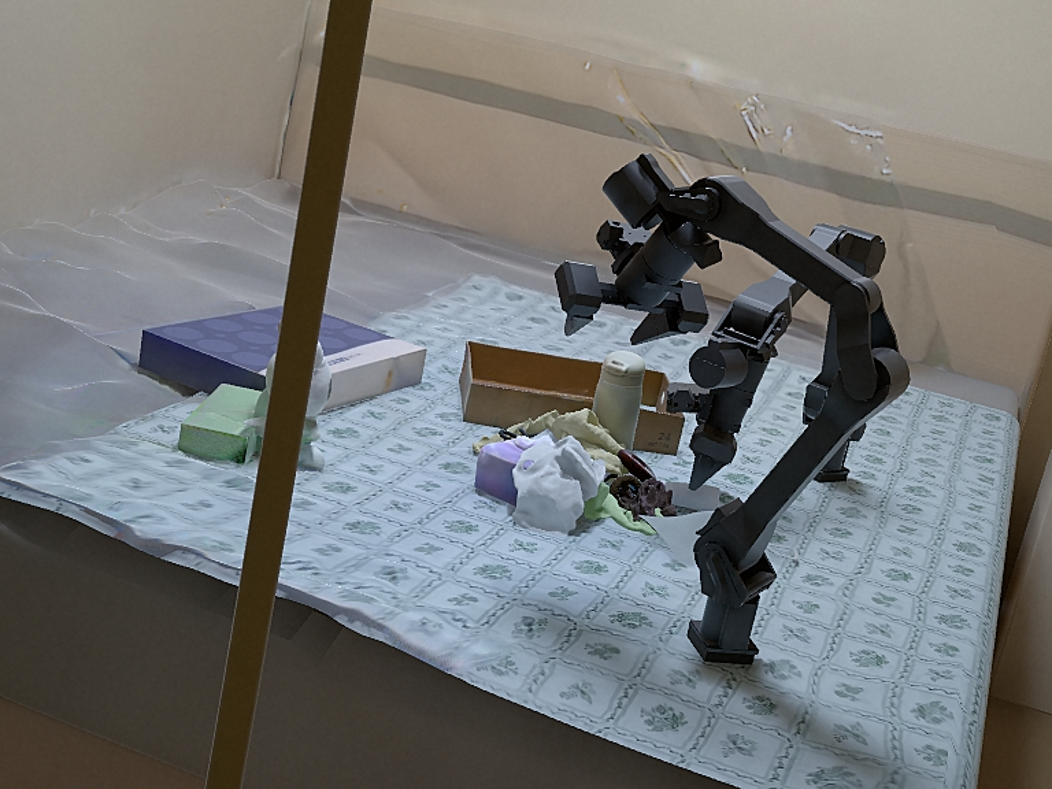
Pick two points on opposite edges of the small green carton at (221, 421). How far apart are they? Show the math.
Actual span ≈ 8.9 cm
Edges: (189, 415), (255, 429)
Apparent span = √((255 − 189)² + (429 − 415)²) = 67 px
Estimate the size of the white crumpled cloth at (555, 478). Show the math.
Actual span ≈ 13.5 cm
Edges: (523, 527), (579, 443)
Apparent span = √((579 − 523)² + (527 − 443)²) = 101 px
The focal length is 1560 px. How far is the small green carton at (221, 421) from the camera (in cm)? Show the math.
Depth = focal length × actual span / apparent span = 1560 × 8.9 / 67 = 207.2 cm
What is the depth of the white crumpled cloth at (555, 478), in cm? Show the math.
Depth = focal length × actual span / apparent span = 1560 × 13.5 / 101 = 208.5 cm
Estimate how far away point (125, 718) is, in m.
1.738
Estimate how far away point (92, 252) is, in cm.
281.8
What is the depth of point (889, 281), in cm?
335.8
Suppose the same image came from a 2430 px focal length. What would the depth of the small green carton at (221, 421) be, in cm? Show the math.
Depth = focal length × actual span / apparent span = 2430 × 8.9 / 67 = 322.8 cm
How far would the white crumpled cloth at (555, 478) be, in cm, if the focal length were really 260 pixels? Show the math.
Depth = focal length × actual span / apparent span = 260 × 13.5 / 101 = 34.8 cm
